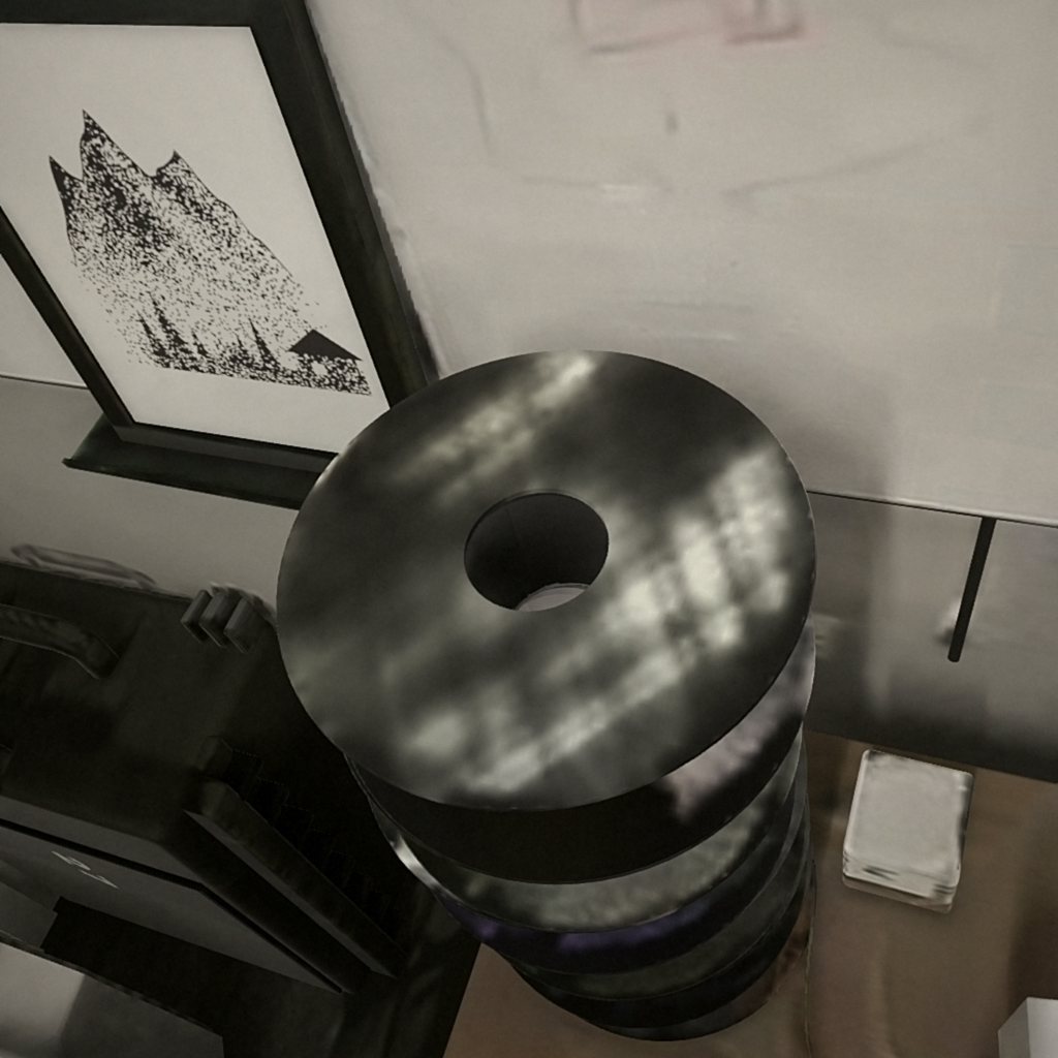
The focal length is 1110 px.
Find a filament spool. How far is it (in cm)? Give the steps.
Position in the image: (454, 703)
Endpoints: (276, 611), (812, 621)
Size in the image = √((812 - 276)² + (621 - 611)²) = 536 px
Real size ≈ 19.1 cm
Distance from the camera = focal length · real size / size in the image = 1110 · 19.1 / 536 = 39.6 cm
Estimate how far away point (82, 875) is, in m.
1.284
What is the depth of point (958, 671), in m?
0.785
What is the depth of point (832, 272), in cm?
51.4
